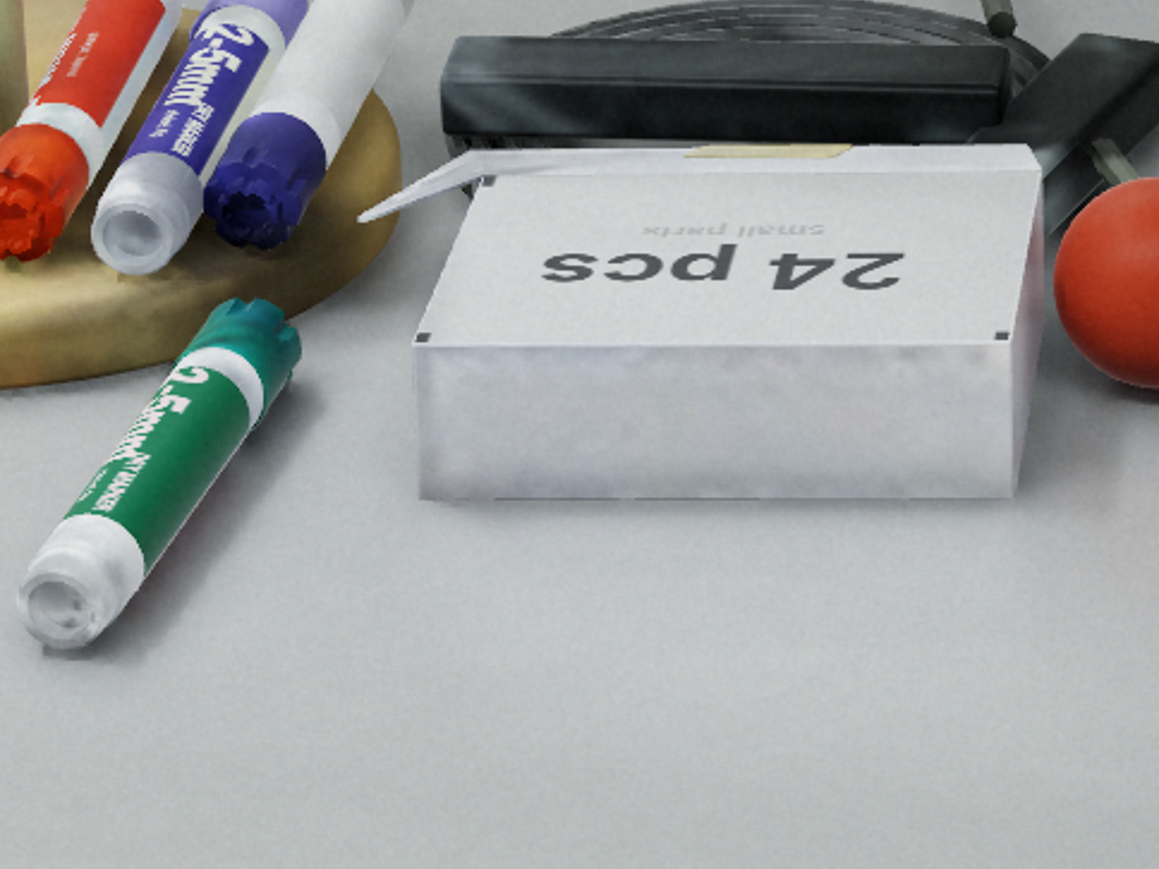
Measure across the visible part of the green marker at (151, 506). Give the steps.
Physical size: about 1.8 cm
Edge pixels: (100, 469), (181, 528)
Size in pixels = sqrt((181 - 100)^2 + (528 - 469)^2) = 100 px
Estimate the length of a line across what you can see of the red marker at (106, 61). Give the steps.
Physical size: about 1.8 cm
Edge pixels: (66, 38), (145, 83)
Size in pixels = sqrt((145 - 66)^2 + (83 - 38)^2) = 91 px
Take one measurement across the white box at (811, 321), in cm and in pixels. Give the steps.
Physical size: about 11.8 cm
Edge pixels: (419, 325), (1043, 320)
Size in pixels = sqrt((1043 - 419)^2 + (325 - 320)^2) = 624 px
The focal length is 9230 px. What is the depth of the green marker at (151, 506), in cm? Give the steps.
Depth = focal length * physical size / size in pixels = 9230 * 1.8 / 100 = 166.1 cm
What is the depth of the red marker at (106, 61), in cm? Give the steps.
Depth = focal length * physical size / size in pixels = 9230 * 1.8 / 91 = 182.6 cm
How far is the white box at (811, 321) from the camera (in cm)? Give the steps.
Depth = focal length * physical size / size in pixels = 9230 * 11.8 / 624 = 174.5 cm
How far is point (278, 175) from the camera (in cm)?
177.2
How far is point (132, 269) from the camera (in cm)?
176.6
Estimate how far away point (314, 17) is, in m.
1.842
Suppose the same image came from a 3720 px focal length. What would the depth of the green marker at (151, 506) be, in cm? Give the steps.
Depth = focal length * physical size / size in pixels = 3720 * 1.8 / 100 = 67.0 cm
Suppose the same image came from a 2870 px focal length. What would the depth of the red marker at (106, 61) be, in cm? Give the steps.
Depth = focal length * physical size / size in pixels = 2870 * 1.8 / 91 = 56.8 cm
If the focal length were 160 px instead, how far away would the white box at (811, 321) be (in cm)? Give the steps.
Depth = focal length * physical size / size in pixels = 160 * 11.8 / 624 = 3.0 cm
